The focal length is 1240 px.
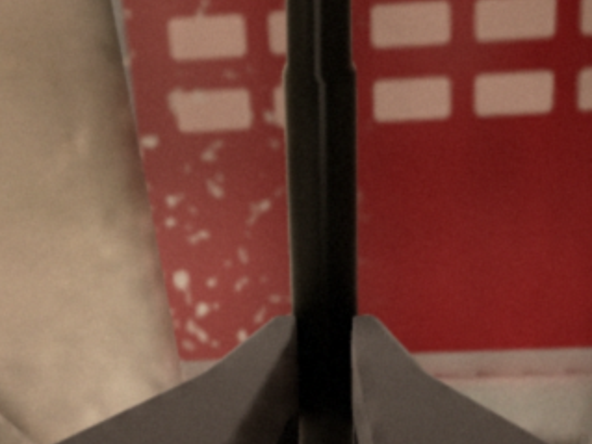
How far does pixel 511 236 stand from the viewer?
0.211 meters

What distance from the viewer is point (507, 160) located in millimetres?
205

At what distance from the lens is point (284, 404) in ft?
0.468

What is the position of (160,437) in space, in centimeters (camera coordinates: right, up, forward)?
(-1.2, -1.8, 10.6)

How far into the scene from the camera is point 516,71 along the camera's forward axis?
0.198 meters

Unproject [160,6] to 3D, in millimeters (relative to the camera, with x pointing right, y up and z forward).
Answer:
(-21, 34, 199)

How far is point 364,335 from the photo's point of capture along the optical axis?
14.8 centimetres

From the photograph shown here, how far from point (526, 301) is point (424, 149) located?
0.034 m

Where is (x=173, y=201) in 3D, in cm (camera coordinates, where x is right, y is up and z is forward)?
(-2.1, 0.3, 21.5)

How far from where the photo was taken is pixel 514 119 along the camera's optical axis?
0.201m

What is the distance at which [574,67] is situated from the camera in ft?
0.644

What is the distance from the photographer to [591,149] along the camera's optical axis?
0.663 ft

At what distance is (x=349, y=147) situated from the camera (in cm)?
14.9
